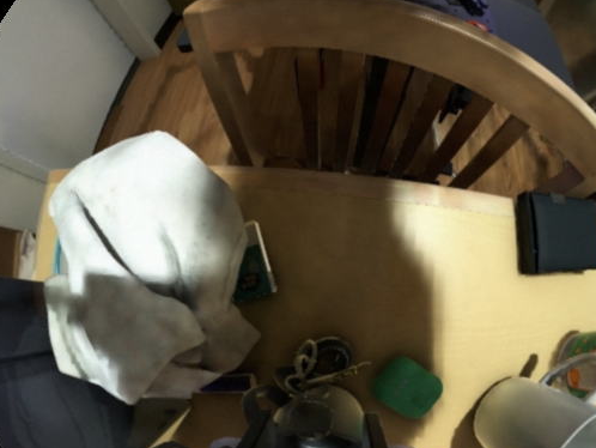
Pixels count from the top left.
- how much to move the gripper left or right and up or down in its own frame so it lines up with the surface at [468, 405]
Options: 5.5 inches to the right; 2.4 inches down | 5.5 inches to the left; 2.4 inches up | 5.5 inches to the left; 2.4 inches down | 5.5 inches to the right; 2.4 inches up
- 5.5 inches to the right; 2.4 inches down
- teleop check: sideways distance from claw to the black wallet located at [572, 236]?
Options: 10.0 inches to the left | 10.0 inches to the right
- 10.0 inches to the right
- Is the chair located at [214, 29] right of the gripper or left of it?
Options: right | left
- left
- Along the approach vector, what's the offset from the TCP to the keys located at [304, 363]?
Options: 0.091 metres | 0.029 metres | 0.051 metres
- 0.091 metres
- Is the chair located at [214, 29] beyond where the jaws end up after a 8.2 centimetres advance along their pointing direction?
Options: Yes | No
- No
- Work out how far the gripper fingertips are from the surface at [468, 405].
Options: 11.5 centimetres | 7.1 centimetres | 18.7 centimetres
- 18.7 centimetres
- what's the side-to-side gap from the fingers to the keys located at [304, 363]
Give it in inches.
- 0.7 inches to the left
